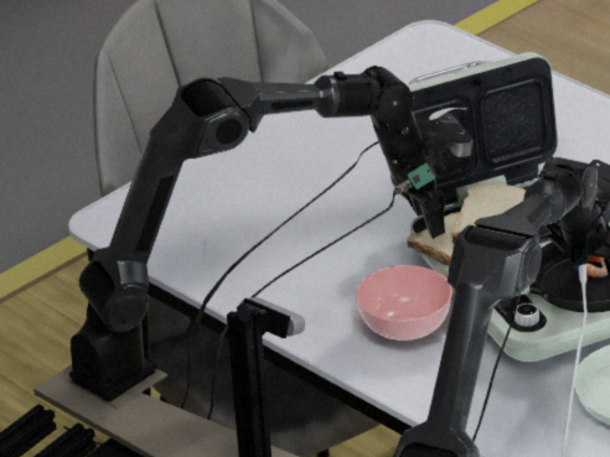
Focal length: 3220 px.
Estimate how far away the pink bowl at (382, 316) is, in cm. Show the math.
Physical span ≈ 13.2 cm
Opposite edges: (357, 302), (450, 302)
Span in pixels = 450 − 357 = 93 px
Depth = focal length × physical span ÷ span in pixels = 3220 × 13.2 ÷ 93 = 457.0 cm
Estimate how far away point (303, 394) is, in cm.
474.1
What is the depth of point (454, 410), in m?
3.892
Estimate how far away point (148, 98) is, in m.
4.859
